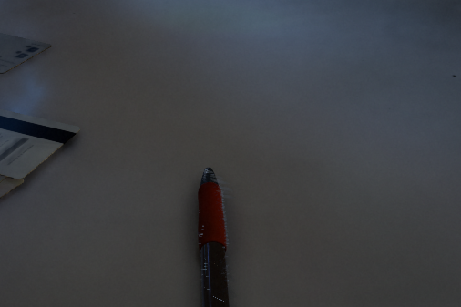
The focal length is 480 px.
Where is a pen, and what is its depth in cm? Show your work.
Pixel: (212, 273)
Edges: (197, 235), (228, 234)
Size in the image = sqrt((228 - 197)^2 + (235 - 234)^2) = 31 px
True size ≈ 1.3 cm
Distance = focal length * true size / size in the image = 480 * 1.3 / 31 = 20.1 cm
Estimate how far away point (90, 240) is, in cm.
22.0
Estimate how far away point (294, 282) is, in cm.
19.5
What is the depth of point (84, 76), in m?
0.35
